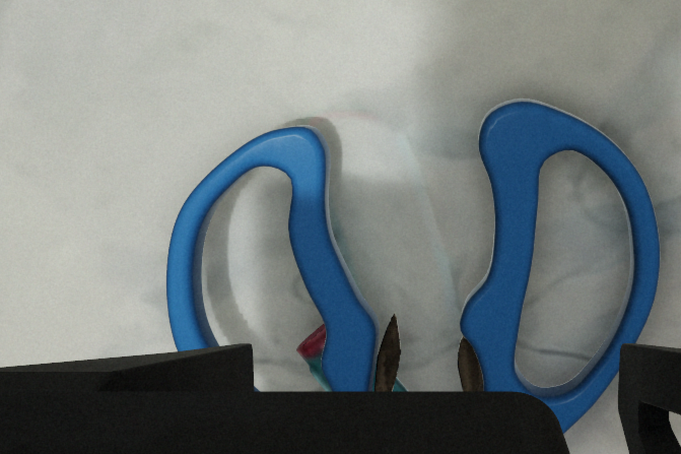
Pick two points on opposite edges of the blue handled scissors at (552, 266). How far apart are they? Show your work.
Real span ≈ 4.3 cm
Endpoints: (490, 261), (658, 277)
Apparent span = √((658 − 490)² + (277 − 261)²) = 169 px
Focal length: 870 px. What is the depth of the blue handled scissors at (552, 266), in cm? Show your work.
Distance from the camera = focal length × real span / apparent span = 870 × 4.3 / 169 = 22.1 cm
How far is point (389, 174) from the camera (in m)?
0.236
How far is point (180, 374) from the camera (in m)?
0.126
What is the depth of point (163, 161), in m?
0.244
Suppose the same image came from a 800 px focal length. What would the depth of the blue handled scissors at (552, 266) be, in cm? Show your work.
Distance from the camera = focal length × real span / apparent span = 800 × 4.3 / 169 = 20.4 cm
